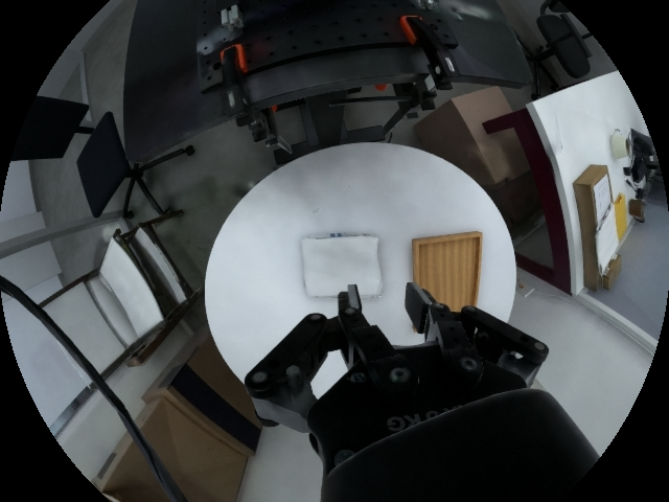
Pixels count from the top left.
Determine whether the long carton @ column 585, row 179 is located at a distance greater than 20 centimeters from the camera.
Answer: Yes
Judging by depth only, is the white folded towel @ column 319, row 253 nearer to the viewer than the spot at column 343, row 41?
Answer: No
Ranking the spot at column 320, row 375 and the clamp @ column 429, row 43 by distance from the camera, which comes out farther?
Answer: The spot at column 320, row 375
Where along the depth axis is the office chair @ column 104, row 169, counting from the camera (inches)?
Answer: ~27.3 inches
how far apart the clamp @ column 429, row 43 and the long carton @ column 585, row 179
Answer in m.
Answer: ~0.746 meters
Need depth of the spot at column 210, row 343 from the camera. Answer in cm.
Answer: ~103.6 centimeters
